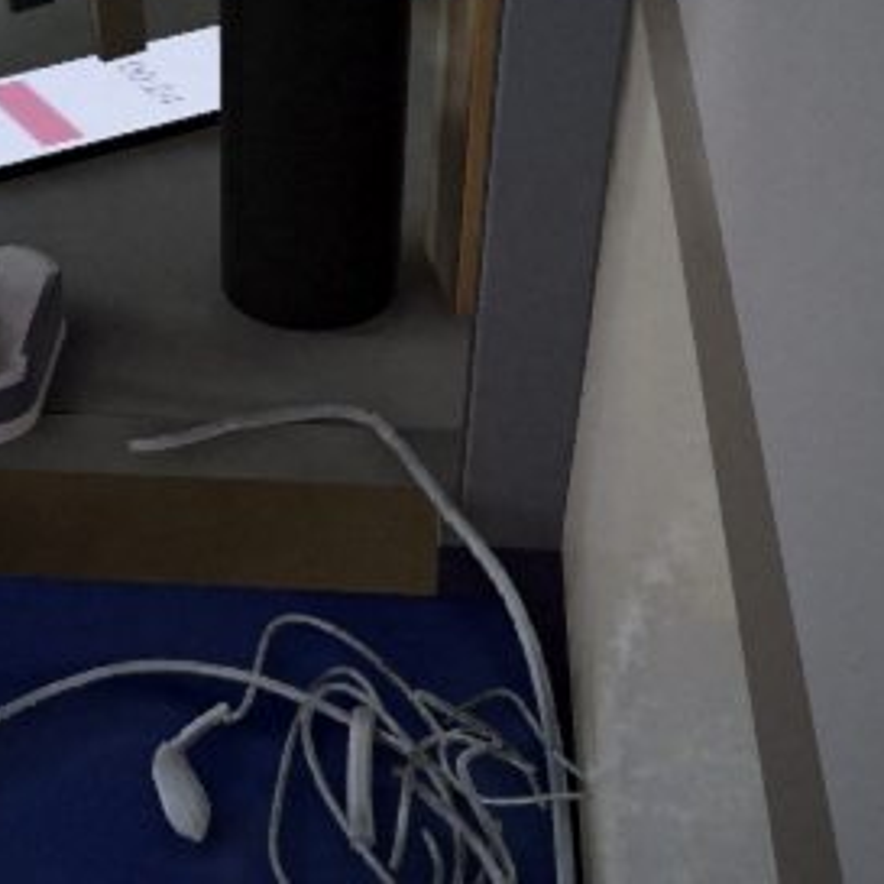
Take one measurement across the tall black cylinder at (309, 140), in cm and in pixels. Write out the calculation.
True span: about 6.4 cm
Edges: (221, 140), (403, 140)
Span in pixels = 403 - 221 = 182 px
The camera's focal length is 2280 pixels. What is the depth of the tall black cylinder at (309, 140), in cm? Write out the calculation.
Distance from the camera = focal length * true span / span in pixels = 2280 * 6.4 / 182 = 80.2 cm
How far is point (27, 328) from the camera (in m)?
0.769
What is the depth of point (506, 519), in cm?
73.9
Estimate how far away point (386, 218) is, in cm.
80.6
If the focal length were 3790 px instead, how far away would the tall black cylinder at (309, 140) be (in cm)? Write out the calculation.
Distance from the camera = focal length * true span / span in pixels = 3790 * 6.4 / 182 = 133.3 cm
